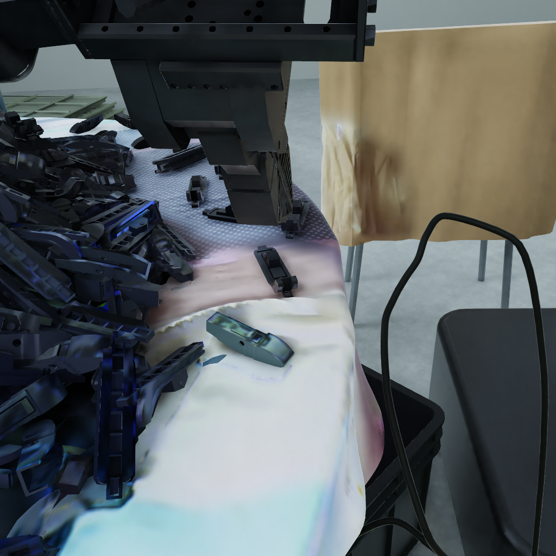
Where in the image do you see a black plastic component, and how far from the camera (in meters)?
[271, 272], 0.369 meters

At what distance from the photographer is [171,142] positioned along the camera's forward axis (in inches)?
8.52

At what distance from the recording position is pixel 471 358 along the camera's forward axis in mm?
994

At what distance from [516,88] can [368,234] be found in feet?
1.446

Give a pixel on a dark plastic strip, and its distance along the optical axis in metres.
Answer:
(189, 159), 0.596 metres

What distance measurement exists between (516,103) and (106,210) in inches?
38.89

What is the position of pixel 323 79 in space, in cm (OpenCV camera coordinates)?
(9.6, -42.2, 112.0)

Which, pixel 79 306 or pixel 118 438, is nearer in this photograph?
pixel 118 438

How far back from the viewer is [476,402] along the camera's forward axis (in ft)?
2.939

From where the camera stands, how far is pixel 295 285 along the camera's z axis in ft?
1.130

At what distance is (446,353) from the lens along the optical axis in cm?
102.5

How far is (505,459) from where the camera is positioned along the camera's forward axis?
0.794 m

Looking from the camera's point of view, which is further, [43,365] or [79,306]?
[79,306]

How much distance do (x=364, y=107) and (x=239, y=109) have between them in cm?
99.6

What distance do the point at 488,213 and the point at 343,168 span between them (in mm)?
363

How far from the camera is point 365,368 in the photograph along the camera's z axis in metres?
0.986

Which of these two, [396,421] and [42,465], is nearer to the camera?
[42,465]

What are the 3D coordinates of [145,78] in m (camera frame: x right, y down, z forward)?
(-0.047, -0.071, 0.188)

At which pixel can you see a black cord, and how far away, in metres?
(413, 495), 0.370 metres

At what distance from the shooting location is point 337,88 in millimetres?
1104
